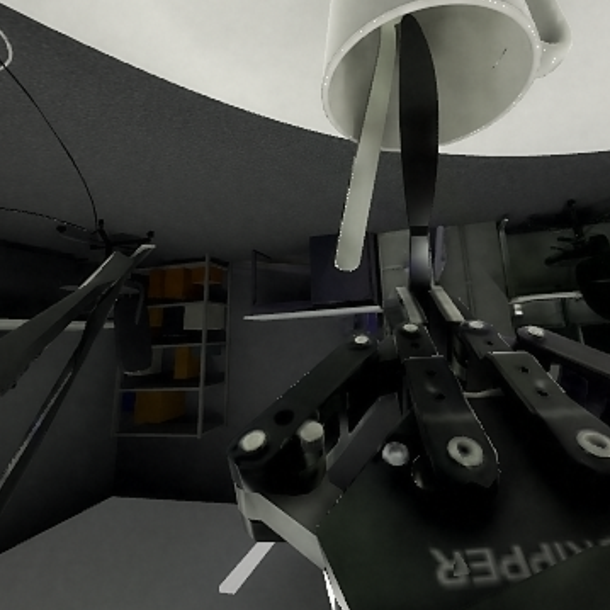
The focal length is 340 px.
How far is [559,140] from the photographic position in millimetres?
326

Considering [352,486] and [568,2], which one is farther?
[568,2]

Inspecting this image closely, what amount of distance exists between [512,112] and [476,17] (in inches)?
7.79

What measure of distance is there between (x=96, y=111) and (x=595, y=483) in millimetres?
1799

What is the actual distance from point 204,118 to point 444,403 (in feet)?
5.348

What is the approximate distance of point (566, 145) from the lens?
1.099ft

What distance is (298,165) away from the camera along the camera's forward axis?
1.804m

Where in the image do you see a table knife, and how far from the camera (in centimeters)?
(423, 141), 13.3 centimeters

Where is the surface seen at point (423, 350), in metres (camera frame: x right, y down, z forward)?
(0.039, 0.014, 0.106)

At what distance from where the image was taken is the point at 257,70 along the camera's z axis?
250 millimetres

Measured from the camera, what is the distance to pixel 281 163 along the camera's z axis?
1789 millimetres

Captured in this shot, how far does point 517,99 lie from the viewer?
0.124 m

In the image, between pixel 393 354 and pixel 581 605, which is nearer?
pixel 581 605

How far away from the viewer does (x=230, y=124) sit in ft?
4.765

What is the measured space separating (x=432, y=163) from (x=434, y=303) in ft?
0.201

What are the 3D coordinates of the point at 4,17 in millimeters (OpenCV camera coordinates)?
(-839, -828, 988)

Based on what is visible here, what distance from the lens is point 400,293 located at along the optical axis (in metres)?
0.149

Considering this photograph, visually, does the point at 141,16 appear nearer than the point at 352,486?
No
